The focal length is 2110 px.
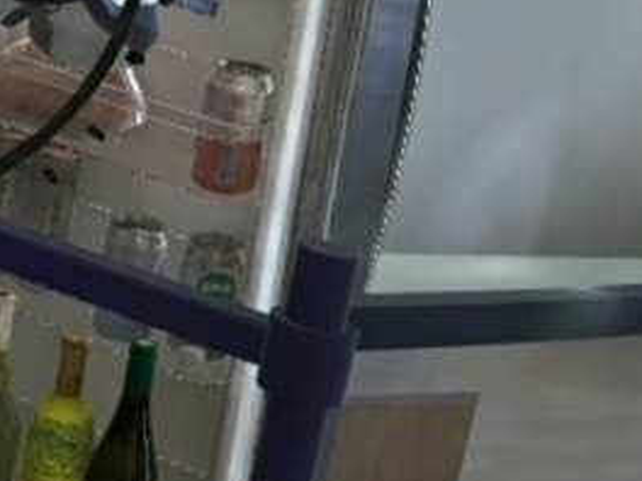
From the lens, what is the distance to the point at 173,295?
110.1cm

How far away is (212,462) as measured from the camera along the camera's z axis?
2.097 metres

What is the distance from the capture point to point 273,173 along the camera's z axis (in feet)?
6.562

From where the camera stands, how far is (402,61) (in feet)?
6.806

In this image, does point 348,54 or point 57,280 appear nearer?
point 57,280

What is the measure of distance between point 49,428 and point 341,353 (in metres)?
1.066

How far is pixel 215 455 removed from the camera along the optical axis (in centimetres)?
209.7

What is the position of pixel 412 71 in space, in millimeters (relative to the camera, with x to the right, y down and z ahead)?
(92, -170, 2133)

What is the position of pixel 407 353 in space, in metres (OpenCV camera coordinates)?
(0.122, 0.160, 3.001)

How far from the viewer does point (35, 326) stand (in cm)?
229.9

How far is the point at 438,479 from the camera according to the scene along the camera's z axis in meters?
2.925

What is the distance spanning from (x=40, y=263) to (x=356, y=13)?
0.892 m

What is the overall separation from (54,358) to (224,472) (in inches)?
11.81

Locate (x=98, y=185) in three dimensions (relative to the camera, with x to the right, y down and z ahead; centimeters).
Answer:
(-23.5, -5.8, 222.5)

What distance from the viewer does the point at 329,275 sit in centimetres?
105.9

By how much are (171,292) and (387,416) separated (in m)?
1.754

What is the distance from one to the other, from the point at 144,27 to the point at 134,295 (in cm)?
50.0

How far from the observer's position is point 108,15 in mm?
1532

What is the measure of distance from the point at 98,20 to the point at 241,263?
0.583m
